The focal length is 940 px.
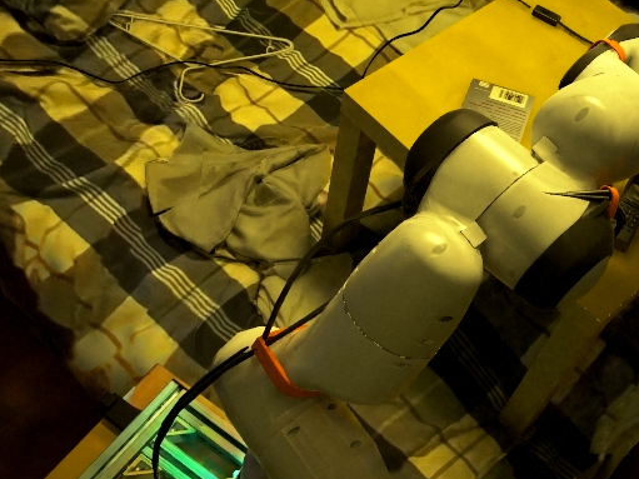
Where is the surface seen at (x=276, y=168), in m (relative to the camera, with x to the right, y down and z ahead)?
(-0.083, -0.139, 1.835)

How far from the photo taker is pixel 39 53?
6.660ft

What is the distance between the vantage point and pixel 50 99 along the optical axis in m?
1.96

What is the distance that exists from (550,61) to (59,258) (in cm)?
97.3

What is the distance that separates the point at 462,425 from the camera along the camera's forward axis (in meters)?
1.64

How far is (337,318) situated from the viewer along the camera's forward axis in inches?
34.57

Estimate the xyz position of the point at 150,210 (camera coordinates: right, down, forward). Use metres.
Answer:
(-0.329, -0.056, 1.841)

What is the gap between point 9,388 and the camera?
230.4 cm

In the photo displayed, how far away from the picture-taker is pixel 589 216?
834 millimetres

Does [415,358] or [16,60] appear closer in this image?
[415,358]

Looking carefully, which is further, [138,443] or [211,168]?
[211,168]

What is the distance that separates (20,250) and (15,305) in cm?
13.2

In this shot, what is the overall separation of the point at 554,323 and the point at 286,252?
1.706 ft

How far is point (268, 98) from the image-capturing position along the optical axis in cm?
206.9

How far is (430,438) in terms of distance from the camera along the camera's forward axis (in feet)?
5.28

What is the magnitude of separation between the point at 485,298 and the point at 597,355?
238 millimetres

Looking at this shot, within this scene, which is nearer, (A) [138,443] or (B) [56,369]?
(A) [138,443]
